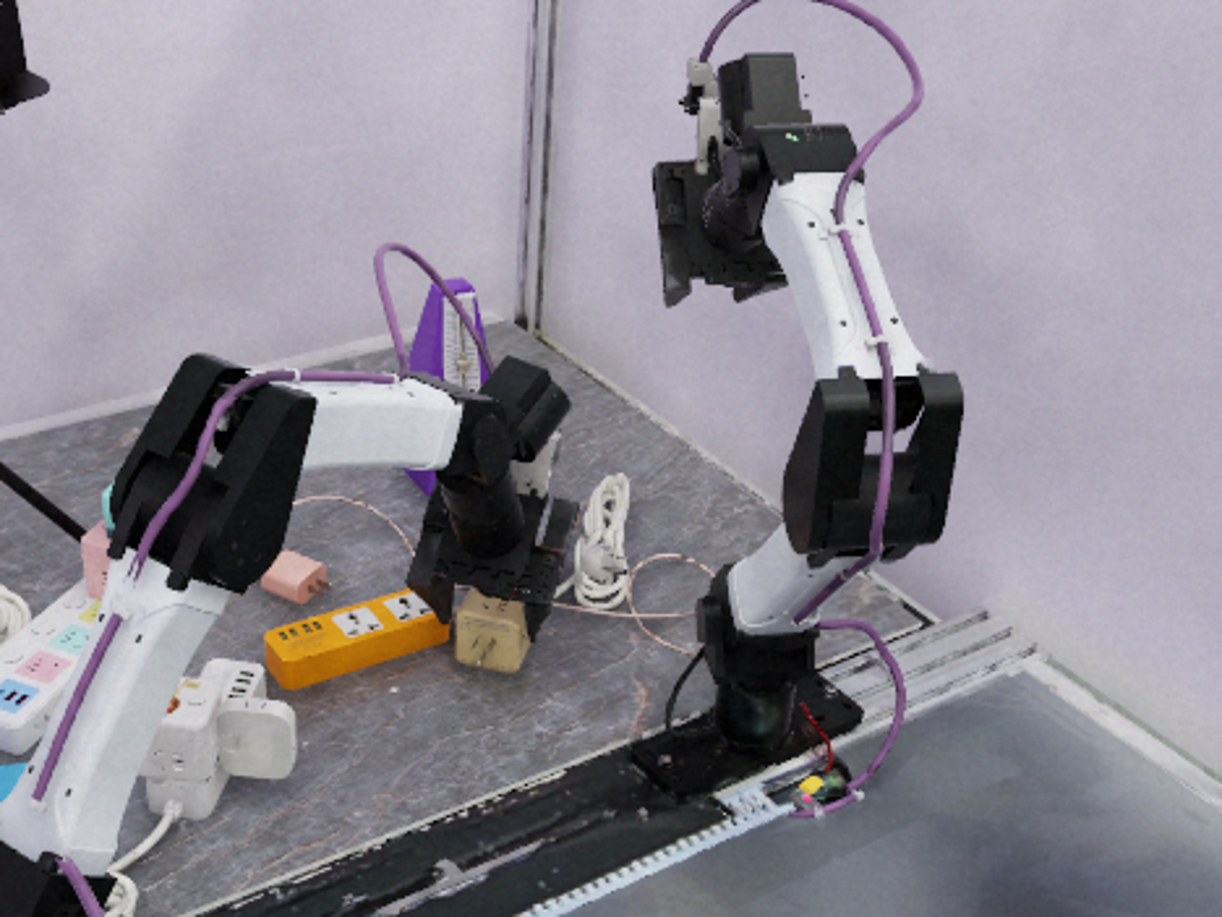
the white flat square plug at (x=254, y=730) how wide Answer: It's about 0.06 meters across.
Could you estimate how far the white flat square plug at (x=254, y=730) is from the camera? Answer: It's roughly 1.29 meters from the lens.
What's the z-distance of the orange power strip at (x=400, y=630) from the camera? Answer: About 1.47 meters from the camera.
